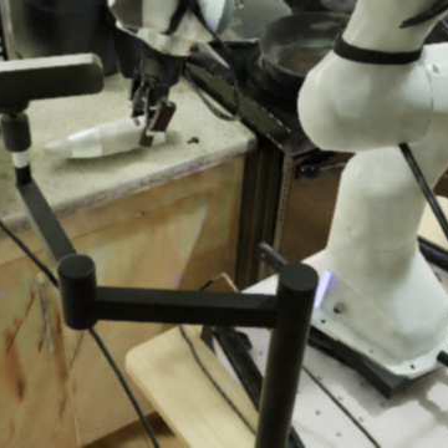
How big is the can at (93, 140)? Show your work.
Actual size ≈ 17.2 cm
Endpoints: (43, 151), (142, 131)
Apparent size = sqrt((142 - 43)^2 + (151 - 131)^2) = 101 px
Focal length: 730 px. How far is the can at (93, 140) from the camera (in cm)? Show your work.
Depth = focal length * actual size / apparent size = 730 * 17.2 / 101 = 124.3 cm
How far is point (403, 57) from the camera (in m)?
0.761
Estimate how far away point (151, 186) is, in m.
1.263
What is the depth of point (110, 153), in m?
1.272
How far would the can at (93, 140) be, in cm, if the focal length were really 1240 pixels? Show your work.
Depth = focal length * actual size / apparent size = 1240 * 17.2 / 101 = 211.2 cm
